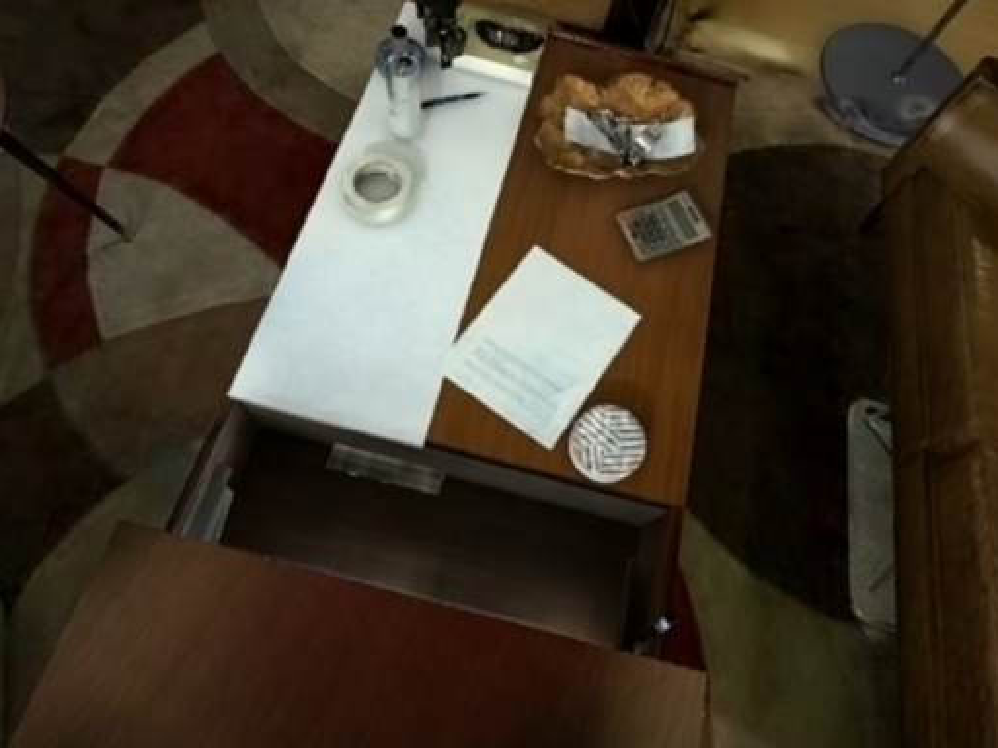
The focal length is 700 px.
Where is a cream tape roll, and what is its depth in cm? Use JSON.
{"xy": [367, 205], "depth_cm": 114.6}
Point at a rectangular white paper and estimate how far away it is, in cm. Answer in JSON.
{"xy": [558, 351], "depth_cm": 111.4}
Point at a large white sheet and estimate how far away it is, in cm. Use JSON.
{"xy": [390, 283], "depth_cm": 113.1}
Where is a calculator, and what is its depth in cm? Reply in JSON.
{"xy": [675, 224], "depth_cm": 123.4}
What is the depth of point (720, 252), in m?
1.732
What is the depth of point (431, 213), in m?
1.200
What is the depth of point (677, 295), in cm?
118.9
